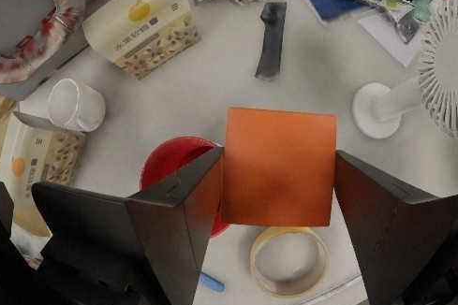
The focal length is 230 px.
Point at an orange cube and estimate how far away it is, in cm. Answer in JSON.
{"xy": [279, 153], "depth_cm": 10.0}
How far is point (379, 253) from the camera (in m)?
0.061
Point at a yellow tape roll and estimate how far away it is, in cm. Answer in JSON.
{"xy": [284, 288], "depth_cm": 22.7}
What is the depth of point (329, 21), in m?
0.286
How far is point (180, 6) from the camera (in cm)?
19.4
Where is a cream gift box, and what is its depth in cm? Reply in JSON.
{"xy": [157, 16], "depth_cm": 18.7}
